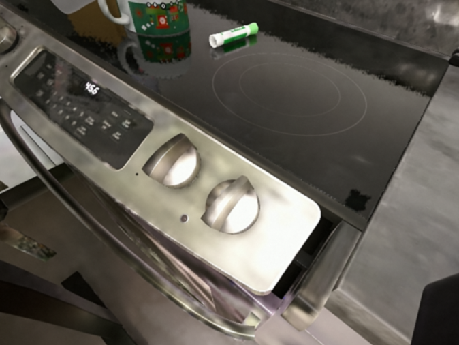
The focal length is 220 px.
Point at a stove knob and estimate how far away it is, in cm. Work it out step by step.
Location: (176, 161)
Edges: (157, 182), (194, 145)
Size in the image = sqrt((194 - 157)**2 + (182 - 145)**2) = 52 px
Actual size ~ 5.3 cm
Depth = focal length * actual size / size in the image = 220 * 5.3 / 52 = 22.4 cm
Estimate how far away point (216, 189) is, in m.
0.207
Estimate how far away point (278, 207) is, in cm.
20.7
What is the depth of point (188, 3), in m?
0.525
